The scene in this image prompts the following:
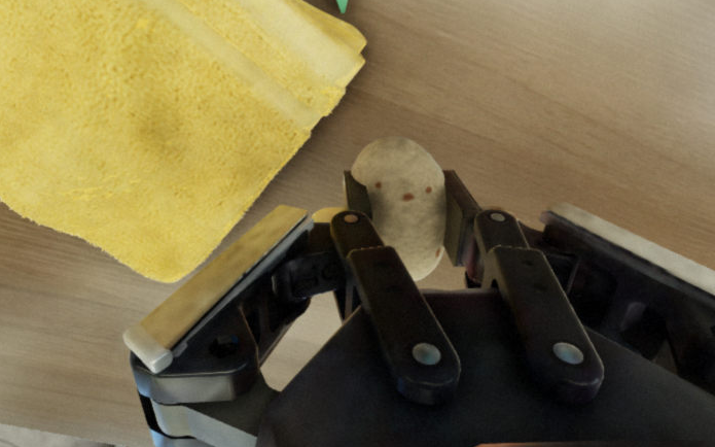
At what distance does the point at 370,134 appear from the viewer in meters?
0.23

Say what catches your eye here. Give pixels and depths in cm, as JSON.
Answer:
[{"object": "yellow towel", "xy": [174, 69], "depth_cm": 18.8}]

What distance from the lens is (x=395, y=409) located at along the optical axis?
72 millimetres

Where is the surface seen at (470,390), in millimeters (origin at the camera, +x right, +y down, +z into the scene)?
(20, 30, 77)

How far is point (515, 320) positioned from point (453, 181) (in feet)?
0.25

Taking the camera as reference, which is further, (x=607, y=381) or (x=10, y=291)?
(x=10, y=291)

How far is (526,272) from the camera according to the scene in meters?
0.10

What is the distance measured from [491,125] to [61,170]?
219mm

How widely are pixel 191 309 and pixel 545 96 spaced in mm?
210

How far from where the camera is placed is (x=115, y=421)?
0.34 metres

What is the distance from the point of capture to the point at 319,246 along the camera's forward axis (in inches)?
4.77

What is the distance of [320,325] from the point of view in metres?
0.30

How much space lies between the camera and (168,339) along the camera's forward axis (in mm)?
75

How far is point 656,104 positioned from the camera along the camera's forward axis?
0.23 m

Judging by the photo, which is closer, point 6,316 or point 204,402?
point 204,402

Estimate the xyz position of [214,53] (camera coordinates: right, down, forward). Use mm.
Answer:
(-66, -78, 187)

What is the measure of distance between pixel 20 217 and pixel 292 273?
219 mm

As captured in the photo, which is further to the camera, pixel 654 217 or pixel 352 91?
pixel 654 217
